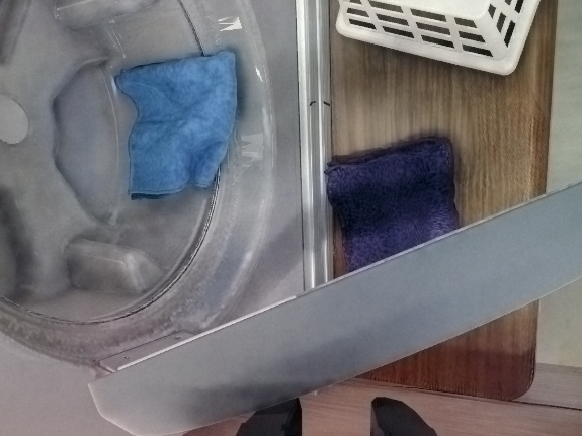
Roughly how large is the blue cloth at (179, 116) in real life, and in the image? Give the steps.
Physical size ≈ 8.5 cm
Opposite edges: (173, 60), (188, 183)
Apparent size = √((188 - 173)² + (183 - 60)²) = 124 px
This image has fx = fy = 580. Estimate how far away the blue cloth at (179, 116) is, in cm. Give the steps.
Depth = focal length × physical size / apparent size = 580 × 8.5 / 124 = 39.8 cm
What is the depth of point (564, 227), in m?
0.154
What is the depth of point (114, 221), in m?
0.446
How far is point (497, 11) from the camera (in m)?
0.373
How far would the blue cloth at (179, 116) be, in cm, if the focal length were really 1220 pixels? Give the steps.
Depth = focal length × physical size / apparent size = 1220 × 8.5 / 124 = 83.6 cm
